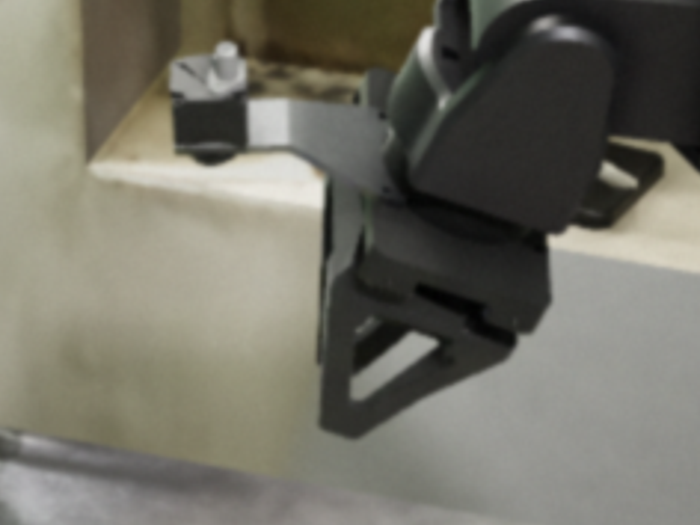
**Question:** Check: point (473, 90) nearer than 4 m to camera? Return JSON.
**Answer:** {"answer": true}

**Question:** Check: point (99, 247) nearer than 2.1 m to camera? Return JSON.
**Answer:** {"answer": false}

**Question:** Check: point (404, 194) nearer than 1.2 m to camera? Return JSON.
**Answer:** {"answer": false}

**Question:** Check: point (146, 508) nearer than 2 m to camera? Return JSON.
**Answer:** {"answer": false}

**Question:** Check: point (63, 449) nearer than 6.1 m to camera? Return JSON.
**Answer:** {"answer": true}

